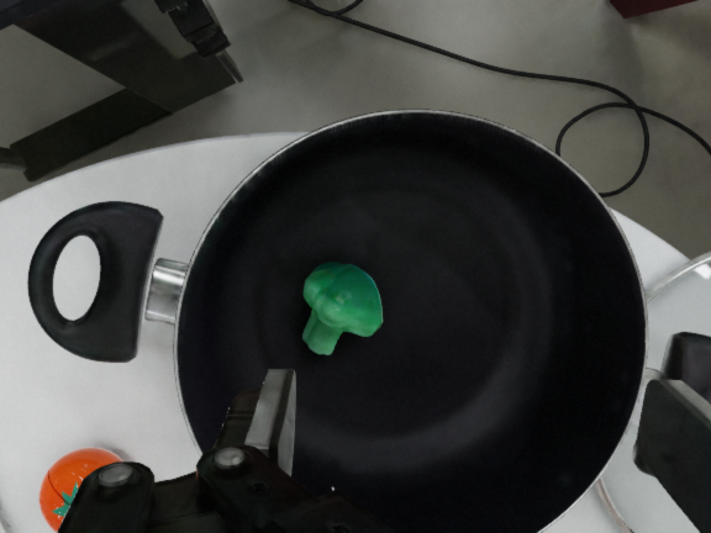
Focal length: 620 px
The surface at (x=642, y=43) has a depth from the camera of one thousand one hundred sixty-seven millimetres.
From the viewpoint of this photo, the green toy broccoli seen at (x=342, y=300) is three hundred sixty-four millimetres away.
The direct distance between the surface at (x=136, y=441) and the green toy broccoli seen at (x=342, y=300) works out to one hundred eighty-three millimetres.
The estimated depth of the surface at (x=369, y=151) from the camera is three hundred ninety-two millimetres.
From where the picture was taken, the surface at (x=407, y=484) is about four hundred sixteen millimetres away.
